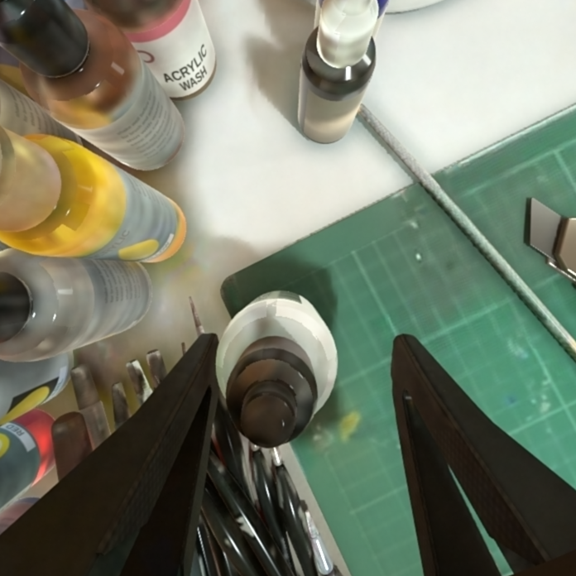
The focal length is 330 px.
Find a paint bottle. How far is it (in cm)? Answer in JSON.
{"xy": [93, 64], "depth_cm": 9.4}
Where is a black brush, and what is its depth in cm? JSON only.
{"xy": [235, 506], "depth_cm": 12.9}
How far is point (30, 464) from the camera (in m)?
0.13
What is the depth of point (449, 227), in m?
0.14
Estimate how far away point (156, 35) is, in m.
0.11
